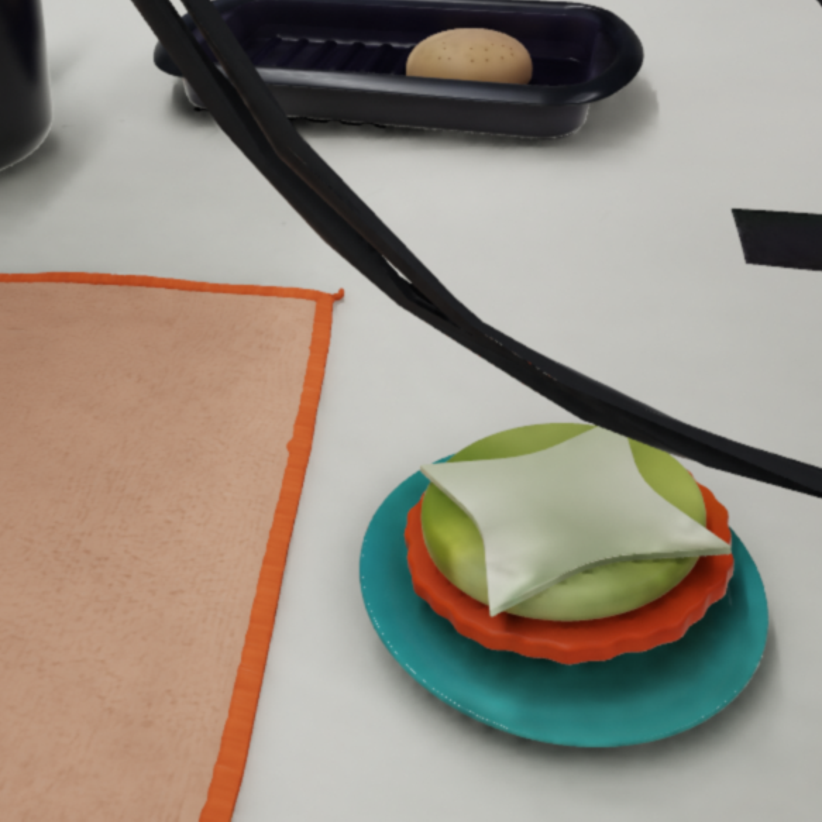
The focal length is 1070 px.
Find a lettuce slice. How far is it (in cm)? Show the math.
Pixel: (628, 580)
Edge pixels: (513, 614), (692, 569)
Size in the image = sqrt((692 - 513)**2 + (614 - 569)**2) = 185 px
Real size ~ 4.2 cm
Depth = focal length * real size / size in the image = 1070 * 4.2 / 185 = 24.3 cm
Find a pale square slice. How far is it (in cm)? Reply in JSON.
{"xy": [595, 509], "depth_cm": 25.0}
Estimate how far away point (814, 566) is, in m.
0.282
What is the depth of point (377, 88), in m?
0.512
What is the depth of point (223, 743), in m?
0.236
